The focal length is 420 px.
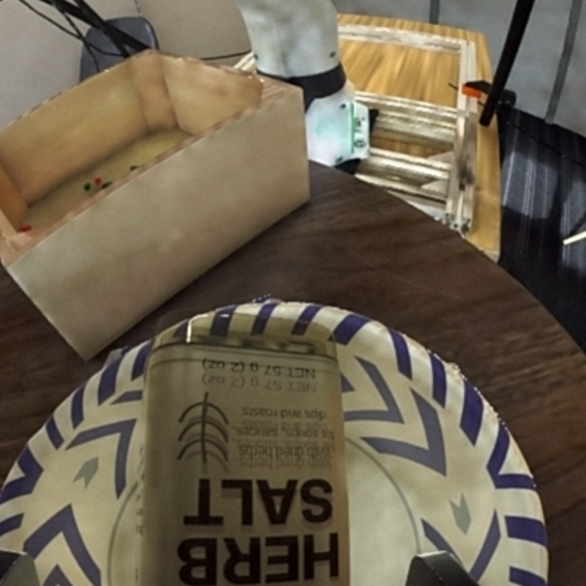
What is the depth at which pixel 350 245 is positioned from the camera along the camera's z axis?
0.629 ft

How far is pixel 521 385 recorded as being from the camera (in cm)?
14.6

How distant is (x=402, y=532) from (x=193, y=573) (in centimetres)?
7.7

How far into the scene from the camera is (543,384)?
0.477 ft

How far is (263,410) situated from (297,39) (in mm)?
474

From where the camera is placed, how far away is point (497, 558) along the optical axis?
0.271 feet

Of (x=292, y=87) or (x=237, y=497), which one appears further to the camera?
(x=292, y=87)

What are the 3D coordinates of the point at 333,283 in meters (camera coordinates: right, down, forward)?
(0.017, -0.004, 0.179)

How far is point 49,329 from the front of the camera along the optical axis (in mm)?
172

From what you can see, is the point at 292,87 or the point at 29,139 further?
the point at 29,139

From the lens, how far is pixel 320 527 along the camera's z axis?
7.2cm

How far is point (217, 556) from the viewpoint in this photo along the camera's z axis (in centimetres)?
6.2

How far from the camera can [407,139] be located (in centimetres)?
66.9

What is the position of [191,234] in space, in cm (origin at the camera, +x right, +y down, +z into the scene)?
(-4.0, -2.4, 16.5)

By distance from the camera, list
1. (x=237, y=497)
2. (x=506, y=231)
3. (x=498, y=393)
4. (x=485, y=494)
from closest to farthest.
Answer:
(x=237, y=497)
(x=485, y=494)
(x=498, y=393)
(x=506, y=231)

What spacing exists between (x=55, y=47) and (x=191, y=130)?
1648 millimetres

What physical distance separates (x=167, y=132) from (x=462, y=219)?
0.399 metres
